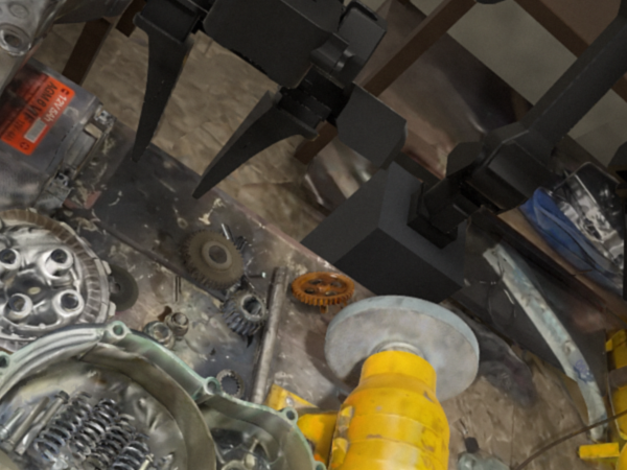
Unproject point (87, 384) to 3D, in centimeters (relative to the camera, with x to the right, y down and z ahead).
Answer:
(-14.1, 9.3, 42.0)

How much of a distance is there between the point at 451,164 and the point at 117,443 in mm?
533

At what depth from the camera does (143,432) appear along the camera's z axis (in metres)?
0.434

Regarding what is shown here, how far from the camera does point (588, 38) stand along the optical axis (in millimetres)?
1576

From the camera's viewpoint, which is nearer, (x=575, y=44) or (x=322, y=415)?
(x=322, y=415)

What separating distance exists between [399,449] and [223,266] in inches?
9.38

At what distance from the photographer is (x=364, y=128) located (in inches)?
13.69

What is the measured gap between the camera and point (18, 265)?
473mm

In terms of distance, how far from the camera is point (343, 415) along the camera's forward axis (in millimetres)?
494

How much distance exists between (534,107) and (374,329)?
0.372 meters

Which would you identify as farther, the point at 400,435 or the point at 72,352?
the point at 400,435

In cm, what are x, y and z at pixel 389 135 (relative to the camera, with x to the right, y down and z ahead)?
(3.9, -5.1, 35.0)

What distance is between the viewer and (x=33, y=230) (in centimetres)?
50.2

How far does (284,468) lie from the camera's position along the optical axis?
17.84 inches

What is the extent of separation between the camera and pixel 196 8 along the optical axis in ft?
1.075

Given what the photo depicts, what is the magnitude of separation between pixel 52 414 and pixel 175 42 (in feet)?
0.761

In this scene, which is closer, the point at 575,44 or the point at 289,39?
the point at 289,39

